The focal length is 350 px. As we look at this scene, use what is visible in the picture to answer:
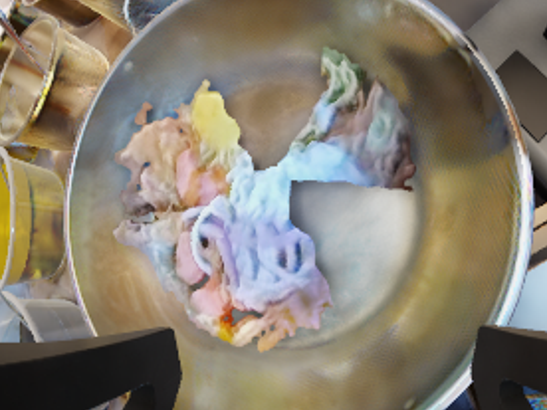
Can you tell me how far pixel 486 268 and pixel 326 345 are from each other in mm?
134

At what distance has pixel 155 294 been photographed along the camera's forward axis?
29.7 cm

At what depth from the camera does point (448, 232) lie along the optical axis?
0.669ft

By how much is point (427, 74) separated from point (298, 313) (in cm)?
19.2

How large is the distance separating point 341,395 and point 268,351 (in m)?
0.076

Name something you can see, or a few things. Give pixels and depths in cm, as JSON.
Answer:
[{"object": "large round metal pan", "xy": [429, 311], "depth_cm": 20.0}]

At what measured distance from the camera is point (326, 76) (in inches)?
10.39

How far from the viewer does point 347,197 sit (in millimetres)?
256

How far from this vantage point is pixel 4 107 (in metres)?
0.362

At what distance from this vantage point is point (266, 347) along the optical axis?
268 millimetres

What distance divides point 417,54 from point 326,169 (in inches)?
3.93

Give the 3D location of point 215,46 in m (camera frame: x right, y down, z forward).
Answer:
(-0.052, -0.131, 0.274)

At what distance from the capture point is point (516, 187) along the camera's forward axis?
148mm

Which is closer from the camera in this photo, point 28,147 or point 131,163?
point 131,163

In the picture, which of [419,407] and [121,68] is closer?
[419,407]

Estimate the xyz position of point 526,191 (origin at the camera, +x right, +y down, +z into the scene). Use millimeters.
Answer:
(123, -4, 142)

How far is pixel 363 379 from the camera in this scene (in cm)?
21.0
